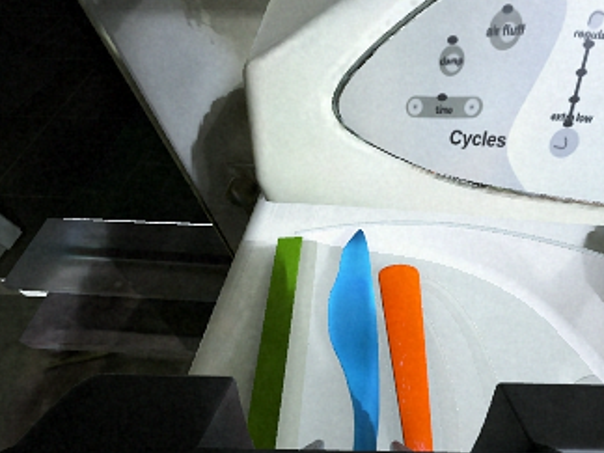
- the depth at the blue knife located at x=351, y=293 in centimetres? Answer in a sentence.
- Measured from the camera, the blue knife located at x=351, y=293 is 19.7 centimetres away.
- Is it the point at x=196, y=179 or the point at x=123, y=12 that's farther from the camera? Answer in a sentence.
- Checking the point at x=196, y=179 against the point at x=123, y=12, the farther from the camera turns out to be the point at x=196, y=179.
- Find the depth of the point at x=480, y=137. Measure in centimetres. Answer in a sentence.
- From the lens, the point at x=480, y=137 is about 19.0 centimetres away.
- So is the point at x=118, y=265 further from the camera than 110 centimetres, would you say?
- Yes.
